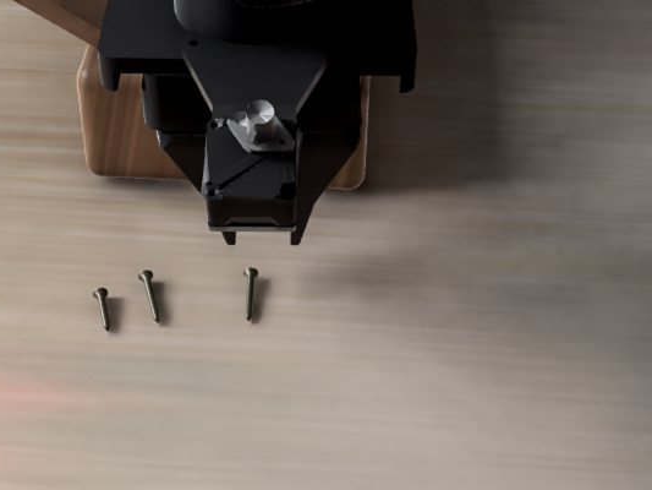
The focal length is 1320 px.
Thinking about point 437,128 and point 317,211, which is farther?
point 437,128

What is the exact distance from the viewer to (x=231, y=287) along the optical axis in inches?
20.35

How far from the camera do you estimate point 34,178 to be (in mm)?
565

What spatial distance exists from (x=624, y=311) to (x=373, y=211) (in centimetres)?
11.2

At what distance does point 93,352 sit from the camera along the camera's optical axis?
48.9 centimetres

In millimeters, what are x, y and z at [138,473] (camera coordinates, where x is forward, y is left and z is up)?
(447, 63, -77)

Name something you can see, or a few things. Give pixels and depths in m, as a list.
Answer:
- small metal screw (247, 273): 0.516 m

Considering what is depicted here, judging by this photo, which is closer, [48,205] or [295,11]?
[295,11]

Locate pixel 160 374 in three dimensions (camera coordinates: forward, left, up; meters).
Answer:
(0.481, 0.060, -0.047)

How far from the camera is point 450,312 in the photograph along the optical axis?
0.509m

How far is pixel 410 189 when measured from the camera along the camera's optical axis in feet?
1.856

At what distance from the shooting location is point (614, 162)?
1.915ft

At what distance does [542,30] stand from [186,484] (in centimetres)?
33.0

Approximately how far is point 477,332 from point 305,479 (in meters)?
0.097

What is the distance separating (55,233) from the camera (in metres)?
0.538

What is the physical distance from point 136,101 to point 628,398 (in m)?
0.225

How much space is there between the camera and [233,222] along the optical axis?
1.233ft

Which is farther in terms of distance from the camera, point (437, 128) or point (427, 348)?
point (437, 128)
